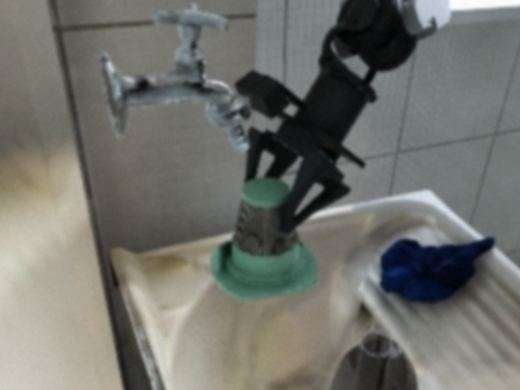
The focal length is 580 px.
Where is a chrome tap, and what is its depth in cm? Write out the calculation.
Position in the image: (178, 78)
Endpoints: (101, 75), (231, 90)
Span in the image = sqrt((231 - 101)^2 + (90 - 75)^2) = 131 px
Real span: about 9.0 cm
Distance = focal length * real span / span in the image = 580 * 9.0 / 131 = 39.8 cm
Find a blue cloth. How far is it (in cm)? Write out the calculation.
Position in the image: (441, 272)
Endpoints: (382, 272), (475, 270)
Span in the image = sqrt((475 - 382)^2 + (272 - 270)^2) = 93 px
Real span: about 13.3 cm
Distance = focal length * real span / span in the image = 580 * 13.3 / 93 = 82.9 cm
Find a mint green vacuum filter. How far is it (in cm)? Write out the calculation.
Position in the image: (271, 270)
Endpoints: (240, 203), (274, 296)
Span in the image = sqrt((274 - 240)^2 + (296 - 203)^2) = 99 px
Real span: about 9.9 cm
Distance = focal length * real span / span in the image = 580 * 9.9 / 99 = 58.0 cm
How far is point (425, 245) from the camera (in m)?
0.897
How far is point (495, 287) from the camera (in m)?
0.817
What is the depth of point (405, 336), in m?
0.779
